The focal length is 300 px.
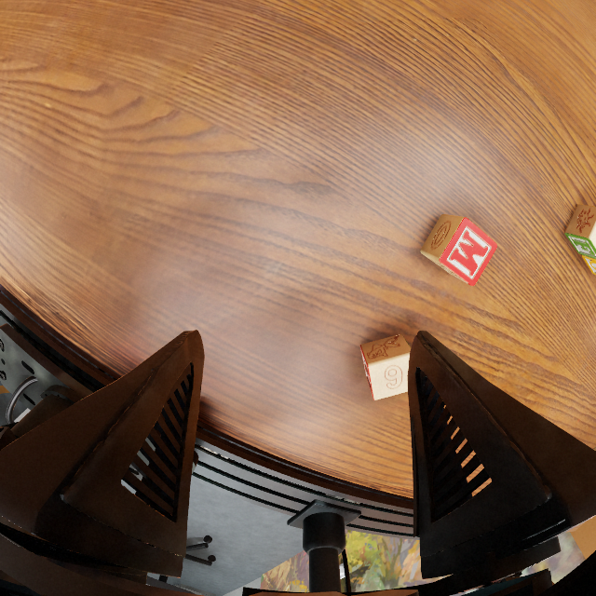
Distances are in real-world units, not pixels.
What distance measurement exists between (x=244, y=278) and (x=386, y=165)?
0.371 feet

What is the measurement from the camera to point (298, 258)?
0.18 m

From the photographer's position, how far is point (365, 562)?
1.02 m

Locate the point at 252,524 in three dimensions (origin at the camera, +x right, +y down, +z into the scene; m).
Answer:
(-0.260, 1.303, 1.393)

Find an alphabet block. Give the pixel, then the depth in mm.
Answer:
[461,237], 149 mm

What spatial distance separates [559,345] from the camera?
0.20m

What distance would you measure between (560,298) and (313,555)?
30.6 cm

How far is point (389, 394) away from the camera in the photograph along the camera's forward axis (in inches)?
7.11

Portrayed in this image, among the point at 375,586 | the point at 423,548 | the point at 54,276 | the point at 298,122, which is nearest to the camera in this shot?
the point at 423,548

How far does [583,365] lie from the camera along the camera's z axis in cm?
21.0

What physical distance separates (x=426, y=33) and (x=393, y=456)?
0.33 m

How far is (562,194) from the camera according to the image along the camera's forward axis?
6.39 inches

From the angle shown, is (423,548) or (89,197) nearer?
(423,548)

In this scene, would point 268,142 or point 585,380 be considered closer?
point 268,142

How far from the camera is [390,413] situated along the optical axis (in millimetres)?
221

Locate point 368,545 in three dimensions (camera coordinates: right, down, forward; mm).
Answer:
(338, 1189, 1093)

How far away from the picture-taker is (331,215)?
176mm

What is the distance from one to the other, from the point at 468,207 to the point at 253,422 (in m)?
0.22
